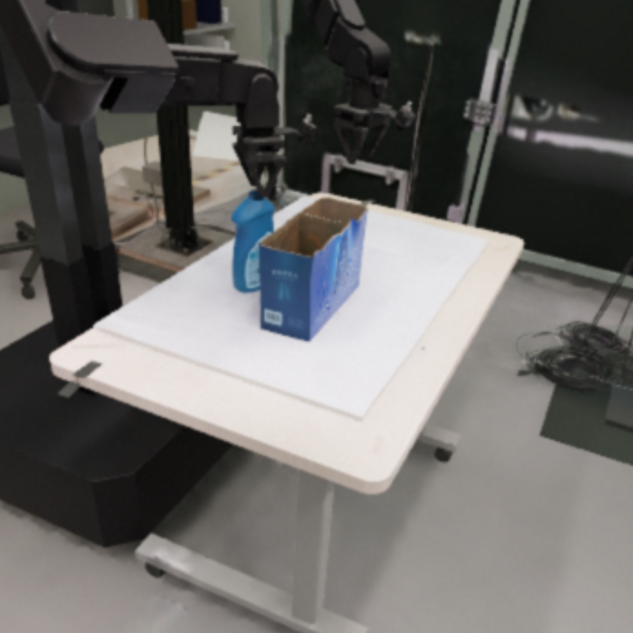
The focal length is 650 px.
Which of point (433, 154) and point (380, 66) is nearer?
point (380, 66)

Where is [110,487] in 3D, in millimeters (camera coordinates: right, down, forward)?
(-440, 370, 1382)

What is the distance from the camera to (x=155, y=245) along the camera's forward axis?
2916 mm

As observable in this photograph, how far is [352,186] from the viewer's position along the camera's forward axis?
3.223 meters

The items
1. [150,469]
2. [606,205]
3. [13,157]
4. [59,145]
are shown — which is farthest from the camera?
[606,205]

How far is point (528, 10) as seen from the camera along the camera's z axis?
255.5 centimetres

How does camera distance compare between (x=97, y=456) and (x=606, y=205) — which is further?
(x=606, y=205)

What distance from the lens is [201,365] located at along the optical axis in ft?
3.440

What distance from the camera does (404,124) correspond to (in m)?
1.183

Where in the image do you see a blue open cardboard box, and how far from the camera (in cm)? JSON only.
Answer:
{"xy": [323, 254], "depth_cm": 107.1}

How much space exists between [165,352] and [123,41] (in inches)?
17.82

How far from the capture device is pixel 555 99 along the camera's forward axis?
2.627 metres

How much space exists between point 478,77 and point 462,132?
22.5 cm

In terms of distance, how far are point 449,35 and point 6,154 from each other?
1.754m

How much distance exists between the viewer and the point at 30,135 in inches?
52.25

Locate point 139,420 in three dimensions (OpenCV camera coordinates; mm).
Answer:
(-417, 250, 1539)

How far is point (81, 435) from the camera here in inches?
58.45

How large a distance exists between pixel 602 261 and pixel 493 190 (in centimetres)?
56.8
